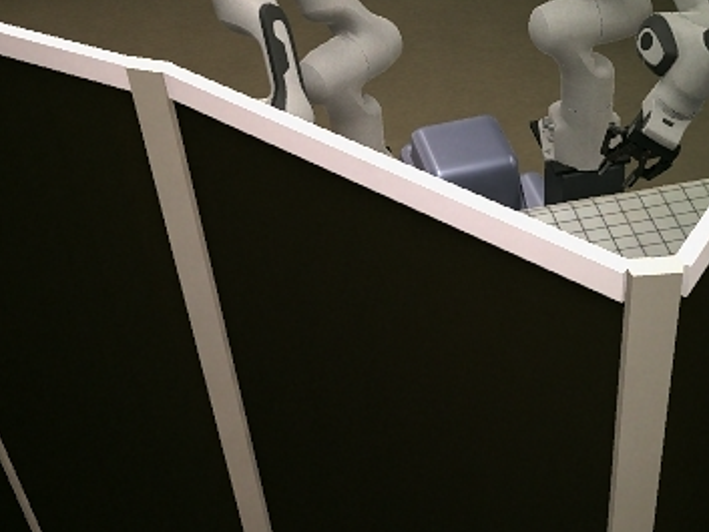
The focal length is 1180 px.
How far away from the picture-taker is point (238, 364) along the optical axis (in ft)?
4.375

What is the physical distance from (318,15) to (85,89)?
1.188 m

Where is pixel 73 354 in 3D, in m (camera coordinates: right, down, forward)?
(-0.363, 0.114, 1.525)

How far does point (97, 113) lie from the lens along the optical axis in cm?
117.6

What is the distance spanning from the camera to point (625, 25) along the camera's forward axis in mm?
2375

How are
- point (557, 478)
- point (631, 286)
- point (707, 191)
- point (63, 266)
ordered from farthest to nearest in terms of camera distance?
point (707, 191) > point (63, 266) > point (557, 478) > point (631, 286)

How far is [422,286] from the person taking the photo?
1.003 m

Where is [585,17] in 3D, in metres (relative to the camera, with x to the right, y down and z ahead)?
(0.460, -0.496, 2.350)

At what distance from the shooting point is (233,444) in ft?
4.710

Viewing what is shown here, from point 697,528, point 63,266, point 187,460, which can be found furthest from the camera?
point 187,460

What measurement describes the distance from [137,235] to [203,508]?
49.0 cm

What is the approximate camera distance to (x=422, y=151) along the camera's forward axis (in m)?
2.653

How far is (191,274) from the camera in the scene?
49.39 inches

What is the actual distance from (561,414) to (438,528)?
0.311m

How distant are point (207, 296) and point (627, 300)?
555 mm

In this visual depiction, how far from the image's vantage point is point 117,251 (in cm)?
131.4

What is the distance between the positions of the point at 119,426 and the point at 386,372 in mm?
587

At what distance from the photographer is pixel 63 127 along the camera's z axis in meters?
1.221

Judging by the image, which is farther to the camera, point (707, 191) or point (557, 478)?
point (707, 191)

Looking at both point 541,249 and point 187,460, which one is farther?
point 187,460

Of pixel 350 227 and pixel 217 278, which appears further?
pixel 217 278

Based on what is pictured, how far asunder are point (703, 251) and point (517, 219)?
13.5 centimetres

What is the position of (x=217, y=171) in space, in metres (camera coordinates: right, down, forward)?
(-0.130, -0.090, 1.127)
